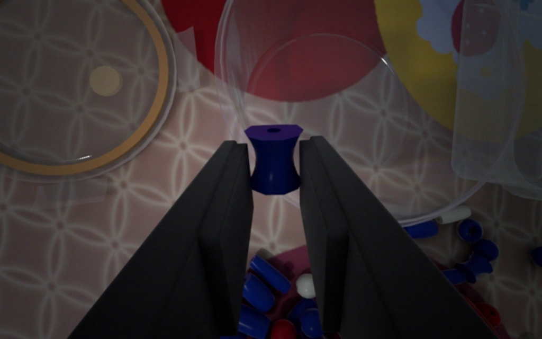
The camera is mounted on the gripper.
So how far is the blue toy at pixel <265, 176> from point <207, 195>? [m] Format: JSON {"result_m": 0.026}
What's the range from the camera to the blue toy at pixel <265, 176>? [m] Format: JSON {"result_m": 0.066}
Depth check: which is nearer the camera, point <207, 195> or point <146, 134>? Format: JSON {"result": "point <207, 195>"}
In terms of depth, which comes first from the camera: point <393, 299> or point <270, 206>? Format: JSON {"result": "point <393, 299>"}
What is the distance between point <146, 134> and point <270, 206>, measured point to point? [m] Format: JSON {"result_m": 0.101}
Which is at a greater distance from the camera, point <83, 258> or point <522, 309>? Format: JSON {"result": "point <522, 309>"}
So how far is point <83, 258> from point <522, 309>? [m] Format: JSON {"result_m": 0.328}
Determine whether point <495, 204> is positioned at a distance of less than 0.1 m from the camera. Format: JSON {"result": false}
